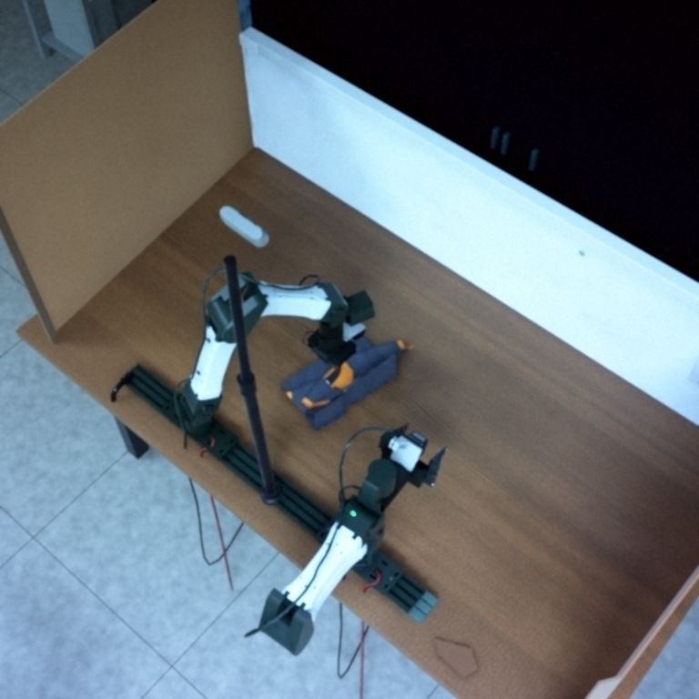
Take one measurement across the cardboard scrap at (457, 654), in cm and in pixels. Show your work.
Actual size ~ 8.8 cm
Edges: (442, 640), (474, 670)
Size in the image = sqrt((474 - 442)**2 + (670 - 640)**2) = 44 px
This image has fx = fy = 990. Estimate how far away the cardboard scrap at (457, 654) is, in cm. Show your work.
Distance from the camera = focal length * actual size / size in the image = 990 * 8.8 / 44 = 198.0 cm
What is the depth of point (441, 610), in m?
2.12
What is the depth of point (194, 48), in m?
2.44
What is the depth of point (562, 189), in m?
2.30
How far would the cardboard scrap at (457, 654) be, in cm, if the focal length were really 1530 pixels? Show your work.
Distance from the camera = focal length * actual size / size in the image = 1530 * 8.8 / 44 = 306.0 cm
